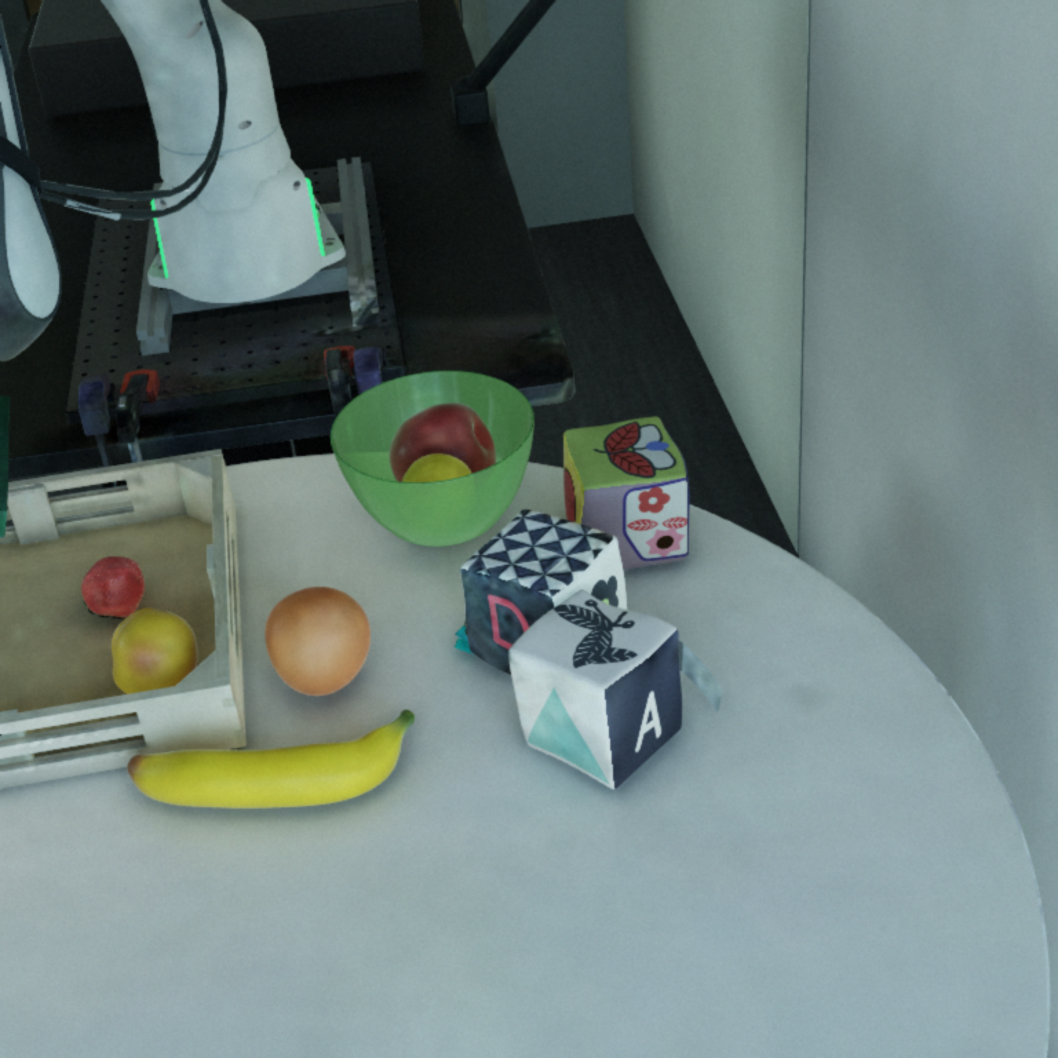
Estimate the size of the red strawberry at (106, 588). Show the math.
Real size ≈ 4.5 cm
Edges: (81, 588), (144, 588)
Size in the image = 144 − 81 = 63 px
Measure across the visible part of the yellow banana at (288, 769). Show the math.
Real size ≈ 16.4 cm
Edges: (144, 793), (400, 751)
Size in the image = √((400 − 144)² + (793 − 751)²) = 259 px
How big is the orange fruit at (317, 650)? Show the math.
Real size ≈ 7.3 cm
Edges: (317, 586), (317, 695)
Size in the image = 695 − 586 = 109 px
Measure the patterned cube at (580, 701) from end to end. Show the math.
Real size ≈ 12.5 cm
Edges: (527, 742), (676, 628)
Size in the image = √((676 − 527)² + (742 − 628)²) = 188 px
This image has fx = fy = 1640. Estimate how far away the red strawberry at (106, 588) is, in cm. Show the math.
Distance from the camera = focal length × real size / size in the image = 1640 × 4.5 / 63 = 117.1 cm
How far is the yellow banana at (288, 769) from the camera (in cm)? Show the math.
Distance from the camera = focal length × real size / size in the image = 1640 × 16.4 / 259 = 103.8 cm
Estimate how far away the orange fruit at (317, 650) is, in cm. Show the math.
Distance from the camera = focal length × real size / size in the image = 1640 × 7.3 / 109 = 109.8 cm
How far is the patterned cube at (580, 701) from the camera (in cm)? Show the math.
Distance from the camera = focal length × real size / size in the image = 1640 × 12.5 / 188 = 109.0 cm
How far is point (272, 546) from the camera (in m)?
1.266
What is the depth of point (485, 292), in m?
1.603
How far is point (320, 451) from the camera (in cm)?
267.2
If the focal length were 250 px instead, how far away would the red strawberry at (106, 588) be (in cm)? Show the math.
Distance from the camera = focal length × real size / size in the image = 250 × 4.5 / 63 = 17.9 cm
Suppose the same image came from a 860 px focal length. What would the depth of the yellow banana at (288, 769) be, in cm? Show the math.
Distance from the camera = focal length × real size / size in the image = 860 × 16.4 / 259 = 54.5 cm
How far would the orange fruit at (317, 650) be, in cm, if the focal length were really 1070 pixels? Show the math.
Distance from the camera = focal length × real size / size in the image = 1070 × 7.3 / 109 = 71.7 cm
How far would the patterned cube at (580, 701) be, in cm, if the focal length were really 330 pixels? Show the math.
Distance from the camera = focal length × real size / size in the image = 330 × 12.5 / 188 = 21.9 cm
